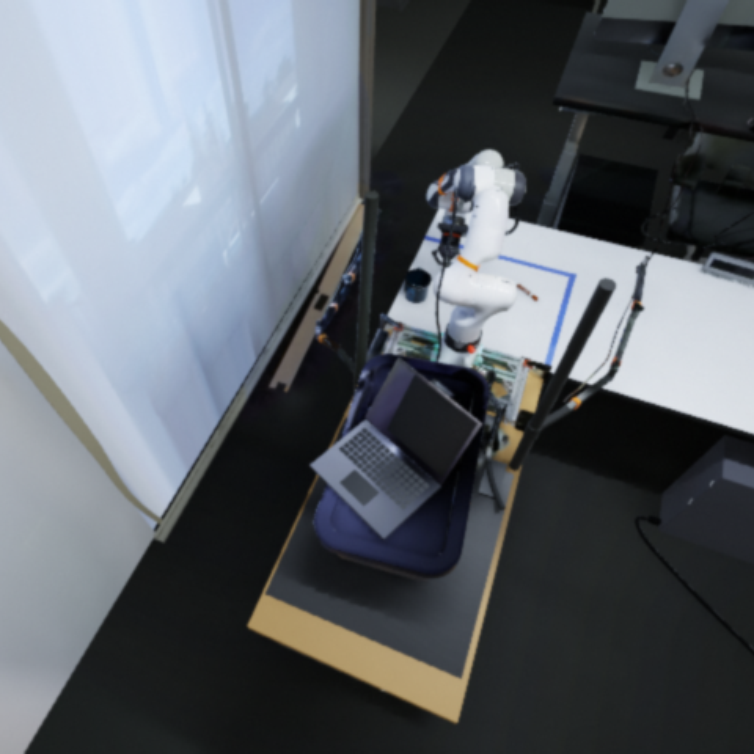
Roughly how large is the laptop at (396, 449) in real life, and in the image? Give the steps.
True size ≈ 40.8 cm
Edge pixels: (349, 507), (443, 392)
Size in the image = √((443 - 349)² + (507 - 392)²) = 149 px
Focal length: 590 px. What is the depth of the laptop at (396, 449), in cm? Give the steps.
Depth = focal length · true size / size in the image = 590 · 40.8 / 149 = 161.6 cm
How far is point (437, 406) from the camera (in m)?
1.63
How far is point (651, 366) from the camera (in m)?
2.12
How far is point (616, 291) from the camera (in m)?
2.33
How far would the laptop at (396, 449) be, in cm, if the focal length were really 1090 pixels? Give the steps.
Depth = focal length · true size / size in the image = 1090 · 40.8 / 149 = 298.5 cm
